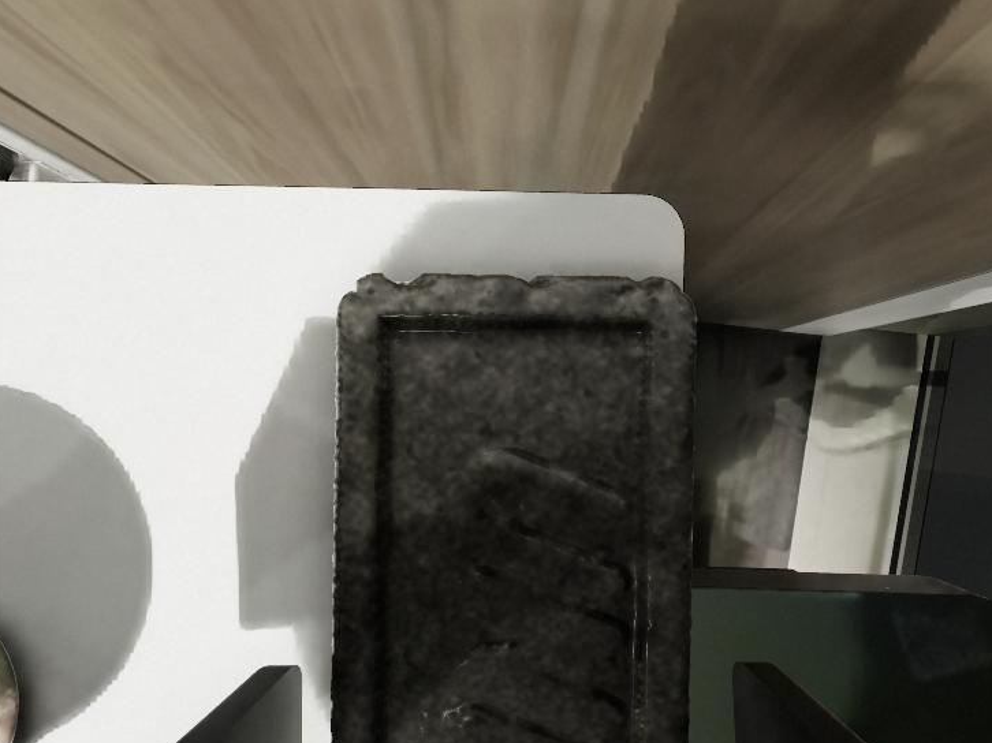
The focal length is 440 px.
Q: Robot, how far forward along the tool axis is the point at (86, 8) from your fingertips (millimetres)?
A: I'd say 159 millimetres.
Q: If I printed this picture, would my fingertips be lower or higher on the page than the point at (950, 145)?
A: In the picture, the fingertips appear lower than the point at (950, 145).
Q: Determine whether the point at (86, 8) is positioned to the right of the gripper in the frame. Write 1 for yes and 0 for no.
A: 0
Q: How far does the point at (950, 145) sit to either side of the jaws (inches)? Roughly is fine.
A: 11 inches right.
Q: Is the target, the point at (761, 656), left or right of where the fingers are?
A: Right for the point at (761, 656).
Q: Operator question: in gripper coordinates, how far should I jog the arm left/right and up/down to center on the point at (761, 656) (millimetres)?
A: The gripper should go 79 millimetres right and 20 millimetres down.
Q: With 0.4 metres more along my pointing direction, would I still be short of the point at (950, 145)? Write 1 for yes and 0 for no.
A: 0
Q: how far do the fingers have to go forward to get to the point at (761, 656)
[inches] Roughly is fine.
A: I'd say 2 inches.
